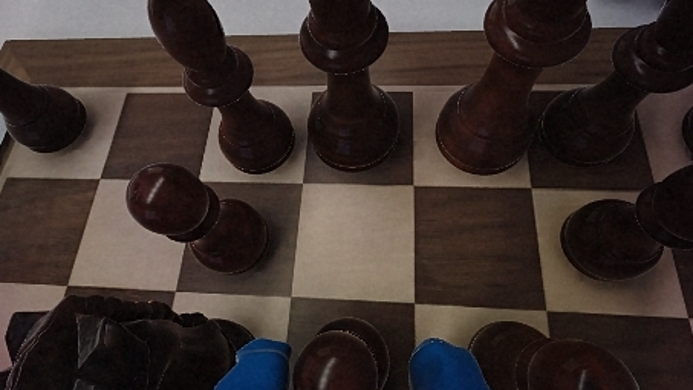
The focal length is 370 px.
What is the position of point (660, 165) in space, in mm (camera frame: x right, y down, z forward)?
(106, -10, 126)

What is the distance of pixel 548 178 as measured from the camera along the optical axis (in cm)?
12.8

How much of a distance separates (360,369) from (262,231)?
0.210ft

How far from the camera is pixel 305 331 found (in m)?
0.118

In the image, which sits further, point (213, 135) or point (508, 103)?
point (213, 135)

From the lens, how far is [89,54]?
0.166 m

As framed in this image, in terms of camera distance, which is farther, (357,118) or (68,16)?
(68,16)

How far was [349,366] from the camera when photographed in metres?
0.065

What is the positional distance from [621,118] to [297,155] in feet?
0.342

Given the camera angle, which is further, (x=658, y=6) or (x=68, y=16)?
(x=68, y=16)

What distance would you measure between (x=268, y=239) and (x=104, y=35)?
147 millimetres

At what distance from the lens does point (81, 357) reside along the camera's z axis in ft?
0.183

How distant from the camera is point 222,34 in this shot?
0.089 m

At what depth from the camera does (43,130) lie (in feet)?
0.452

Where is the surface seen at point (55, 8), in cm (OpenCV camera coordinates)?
(-15.4, -9.9, 19.6)

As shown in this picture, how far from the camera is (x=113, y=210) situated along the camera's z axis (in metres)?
0.138

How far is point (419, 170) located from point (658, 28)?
0.237 feet
